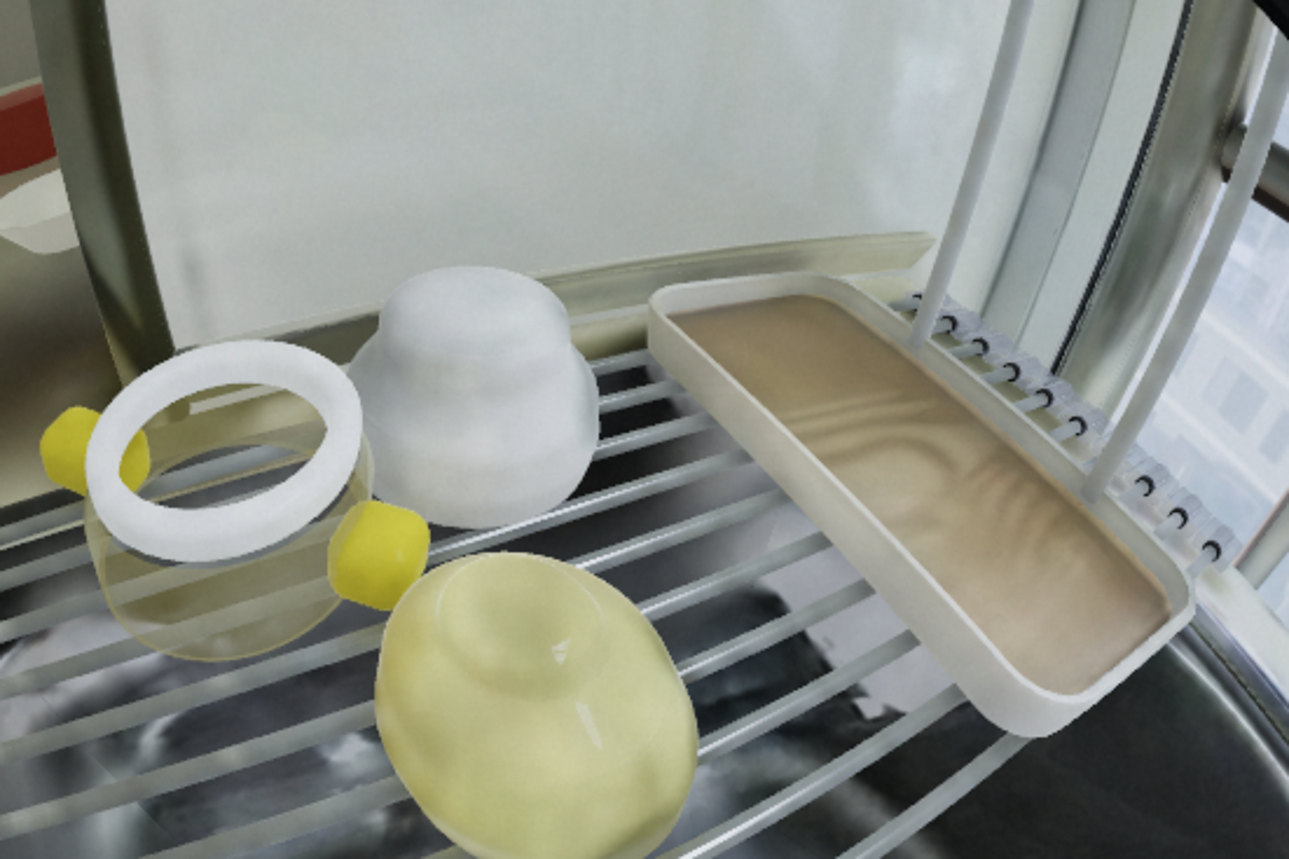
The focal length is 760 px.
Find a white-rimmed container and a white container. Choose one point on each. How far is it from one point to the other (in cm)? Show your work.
White-rimmed container: pixel (300, 583), depth: about 16.1 cm
White container: pixel (445, 368), depth: about 17.4 cm
Difference in the image plane: about 5.8 cm
Depth difference = 17.4 - 16.1 = 1.3 cm
Straight-line distance = sqrt(difference in the image plane^2 + depth difference^2) = sqrt(5.8^2 + 1.3^2) = 5.9 cm
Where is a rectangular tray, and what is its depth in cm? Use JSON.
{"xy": [815, 392], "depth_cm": 23.9}
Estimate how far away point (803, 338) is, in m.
0.263
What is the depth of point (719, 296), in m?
0.274
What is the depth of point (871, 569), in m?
0.190
